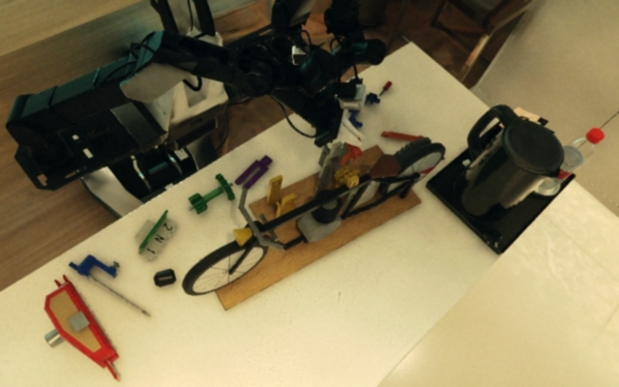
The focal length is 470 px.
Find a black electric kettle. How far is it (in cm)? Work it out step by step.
Location: (499, 192)
Opposite edges: (460, 206), (541, 124)
Size in pixels = √((541 − 460)² + (206 − 124)²) = 115 px
Physical size ≈ 25.2 cm
Depth = focal length × physical size / size in pixels = 470 × 25.2 / 115 = 103.0 cm
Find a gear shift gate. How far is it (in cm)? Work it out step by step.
Location: (151, 240)
Opposite edges: (139, 254), (167, 215)
Size in pixels = √((167 − 139)² + (254 − 215)²) = 48 px
Physical size ≈ 9.7 cm
Depth = focal length × physical size / size in pixels = 470 × 9.7 / 48 = 95.0 cm
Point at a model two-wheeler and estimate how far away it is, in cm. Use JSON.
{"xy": [275, 253], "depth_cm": 101.0}
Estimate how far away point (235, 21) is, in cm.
247.4
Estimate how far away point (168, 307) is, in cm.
93.1
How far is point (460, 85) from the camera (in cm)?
137.0
